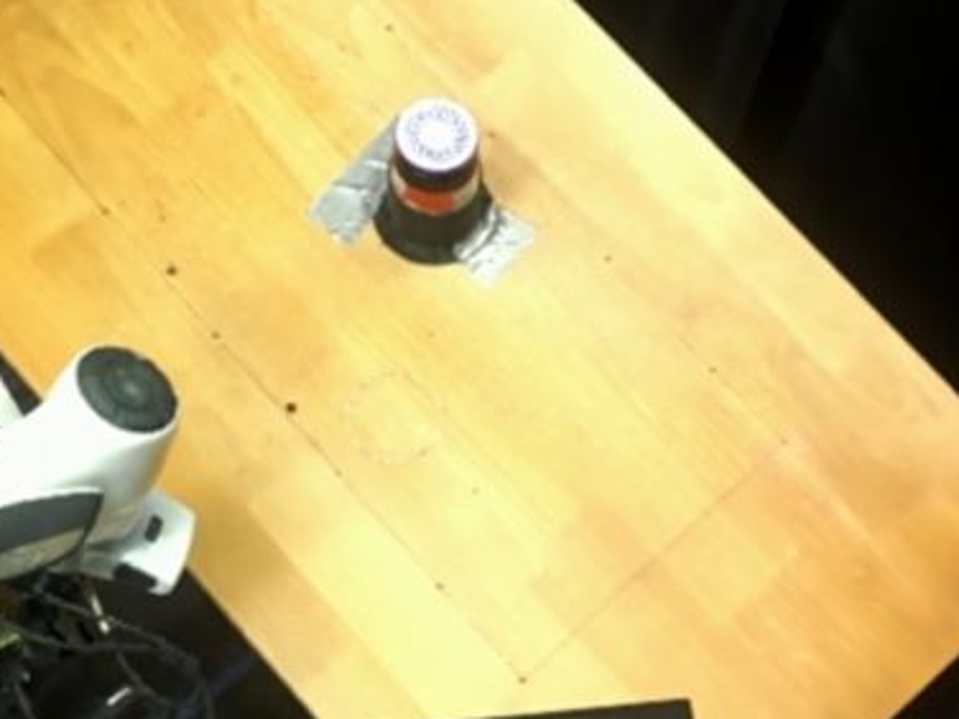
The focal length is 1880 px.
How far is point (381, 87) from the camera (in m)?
1.661
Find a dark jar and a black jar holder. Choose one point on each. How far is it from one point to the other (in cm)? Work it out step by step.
Dark jar: at (409, 182), depth: about 152.0 cm
Black jar holder: at (434, 233), depth: about 158.3 cm
Difference across the image: about 3.5 cm
Depth difference = 158.3 - 152.0 = 6.3 cm
Straight-line distance = sqrt(difference across the image^2 + depth difference^2) = sqrt(3.5^2 + 6.3^2) = 7.2 cm
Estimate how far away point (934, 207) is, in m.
1.974
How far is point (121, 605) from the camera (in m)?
2.364
